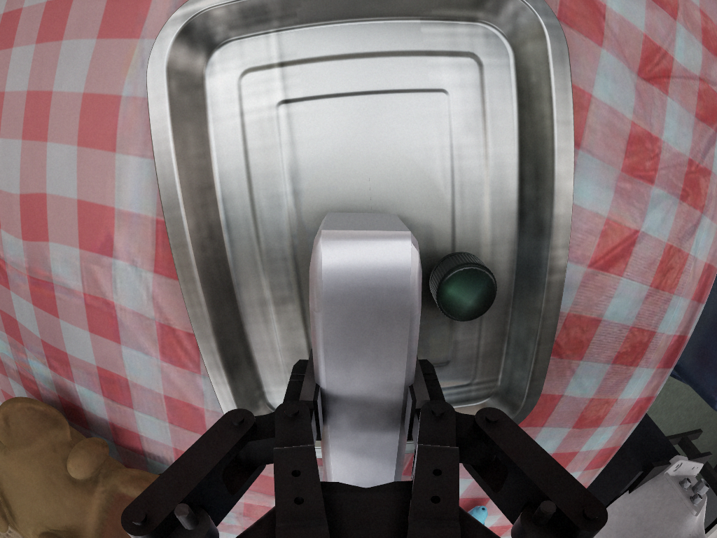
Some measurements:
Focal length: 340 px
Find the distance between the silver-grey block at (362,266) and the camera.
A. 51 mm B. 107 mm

B

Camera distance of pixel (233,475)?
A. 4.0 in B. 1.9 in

A

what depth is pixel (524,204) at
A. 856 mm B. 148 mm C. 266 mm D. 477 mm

B

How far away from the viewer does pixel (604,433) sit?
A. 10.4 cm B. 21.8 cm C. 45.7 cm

B

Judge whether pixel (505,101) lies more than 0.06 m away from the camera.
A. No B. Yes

B

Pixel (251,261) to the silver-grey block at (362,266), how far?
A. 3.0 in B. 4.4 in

A

